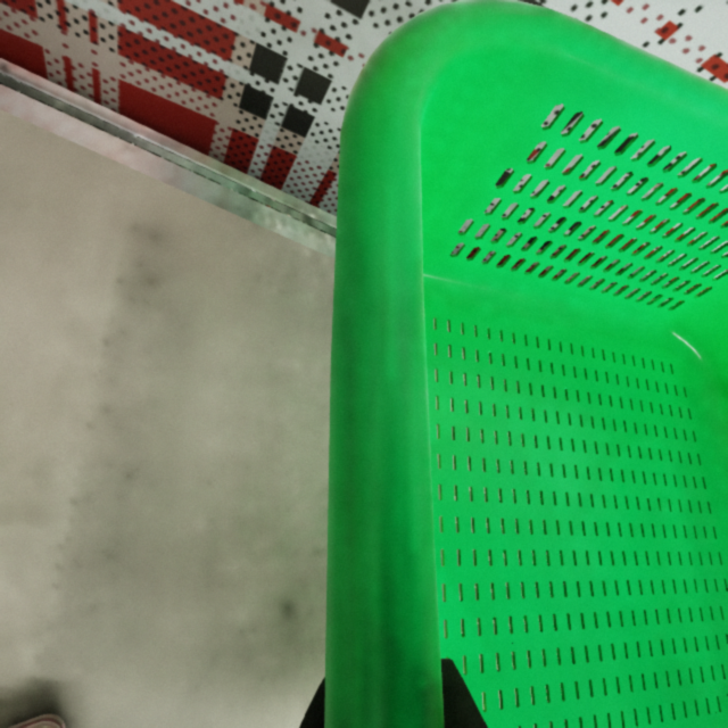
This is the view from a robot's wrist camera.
Is the spot at (x=140, y=464) more than 16 centimetres from where the picture was taken? -> yes
Is the green basket @ (x=605, y=480) more than 14 centimetres from where the picture was taken? -> yes
Is the spot at (x=152, y=416) more than 60 centimetres from where the picture was taken? -> no
